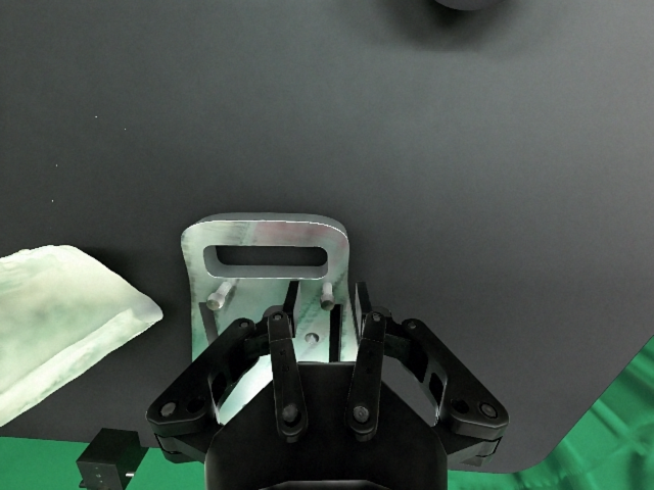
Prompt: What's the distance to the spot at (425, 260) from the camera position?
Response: 0.210 m

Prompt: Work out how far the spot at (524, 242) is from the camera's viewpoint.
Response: 0.203 m

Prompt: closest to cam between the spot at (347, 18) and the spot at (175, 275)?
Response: The spot at (347, 18)

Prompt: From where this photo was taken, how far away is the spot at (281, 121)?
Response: 0.167 m

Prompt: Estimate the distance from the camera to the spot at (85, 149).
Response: 0.174 m

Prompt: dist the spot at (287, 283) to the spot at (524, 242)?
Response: 0.204 m

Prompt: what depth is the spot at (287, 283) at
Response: 0.194 m

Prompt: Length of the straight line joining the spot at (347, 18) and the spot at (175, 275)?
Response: 0.235 m

